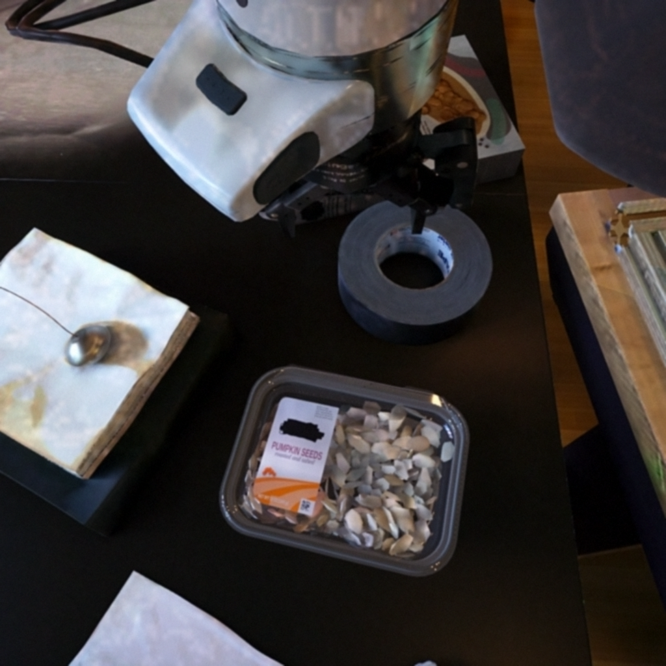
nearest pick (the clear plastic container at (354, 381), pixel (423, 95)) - pixel (423, 95)
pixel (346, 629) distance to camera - 0.439 metres
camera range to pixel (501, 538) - 0.468 metres
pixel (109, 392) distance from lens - 0.443 metres
